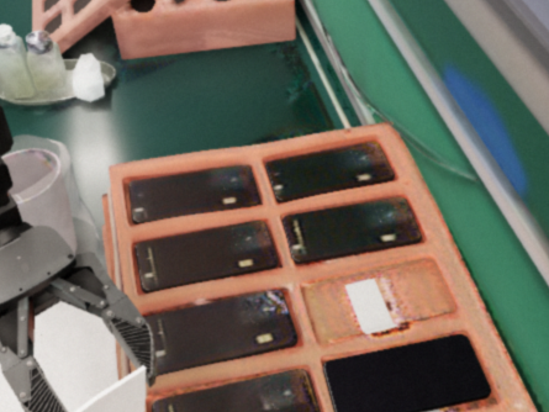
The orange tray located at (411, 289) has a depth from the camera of 831 mm.
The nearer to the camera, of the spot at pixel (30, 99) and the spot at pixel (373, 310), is the spot at pixel (373, 310).
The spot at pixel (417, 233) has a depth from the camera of 871 mm.
